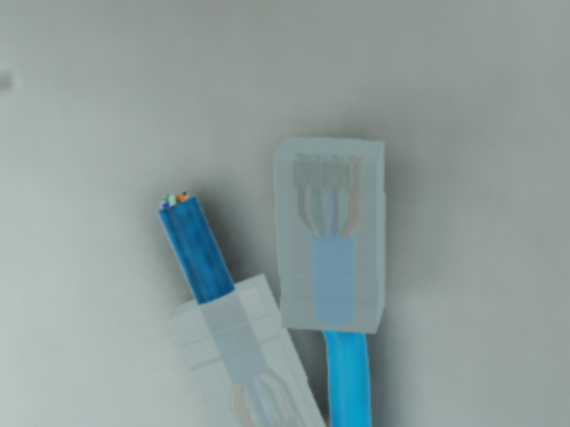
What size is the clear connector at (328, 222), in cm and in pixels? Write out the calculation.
True size ≈ 2.3 cm
Edge pixels: (328, 137), (328, 330)
Size in pixels = 330 - 137 = 193 px
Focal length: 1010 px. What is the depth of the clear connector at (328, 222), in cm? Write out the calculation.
Depth = focal length * true size / size in pixels = 1010 * 2.3 / 193 = 12.0 cm
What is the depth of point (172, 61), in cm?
12.3
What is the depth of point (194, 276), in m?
0.122
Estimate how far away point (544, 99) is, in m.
0.125
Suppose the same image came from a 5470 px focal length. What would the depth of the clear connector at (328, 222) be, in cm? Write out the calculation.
Depth = focal length * true size / size in pixels = 5470 * 2.3 / 193 = 65.2 cm
